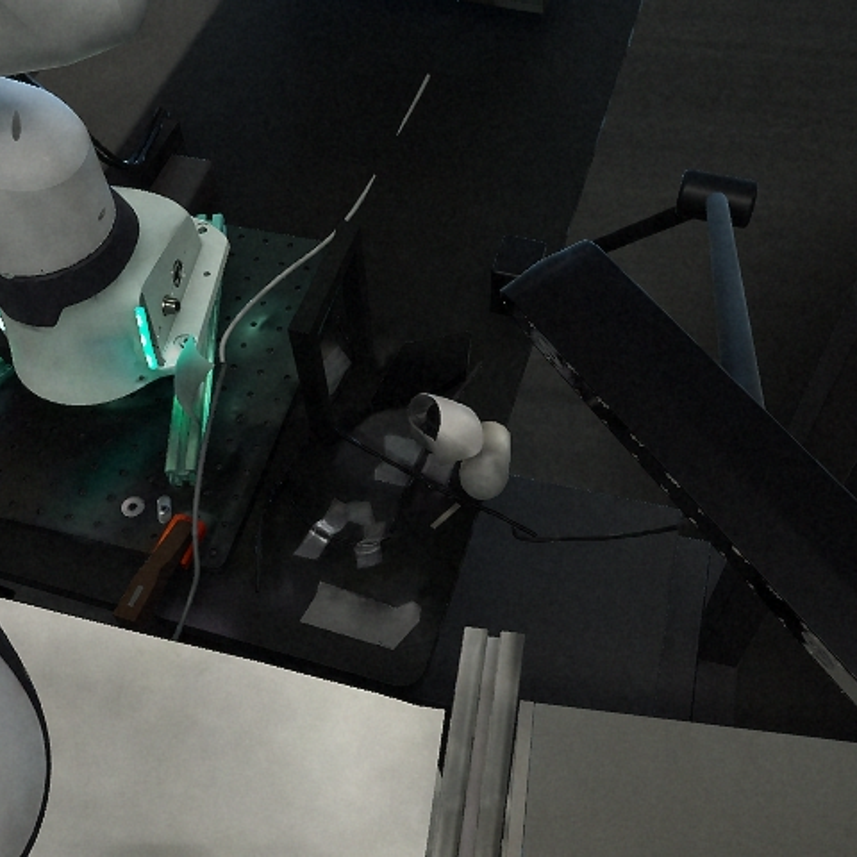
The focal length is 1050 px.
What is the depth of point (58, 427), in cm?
90.9
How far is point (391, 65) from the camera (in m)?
1.192
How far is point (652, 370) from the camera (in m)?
0.305
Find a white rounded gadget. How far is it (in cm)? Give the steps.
Position in the image: (490, 472)
Edges: (420, 394), (506, 480)
Size in pixels = √((506 − 420)² + (480 − 394)²) = 122 px
Real size ≈ 9.9 cm
Distance from the camera = focal length × real size ÷ size in pixels = 1050 × 9.9 ÷ 122 = 85.2 cm
